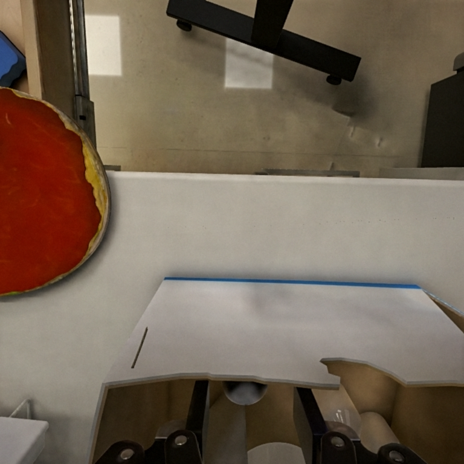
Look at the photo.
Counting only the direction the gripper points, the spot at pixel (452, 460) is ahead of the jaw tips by 33 mm.
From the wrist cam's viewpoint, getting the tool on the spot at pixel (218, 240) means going up.
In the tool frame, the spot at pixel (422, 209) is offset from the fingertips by 139 mm right, 97 mm up and 83 mm forward.
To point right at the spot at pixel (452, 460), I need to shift 135 mm right and 67 mm down.
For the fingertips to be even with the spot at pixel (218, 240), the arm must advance 85 mm.
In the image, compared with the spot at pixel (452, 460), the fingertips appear higher.
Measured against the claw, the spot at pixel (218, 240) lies left.
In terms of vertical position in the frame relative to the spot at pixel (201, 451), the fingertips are further up.
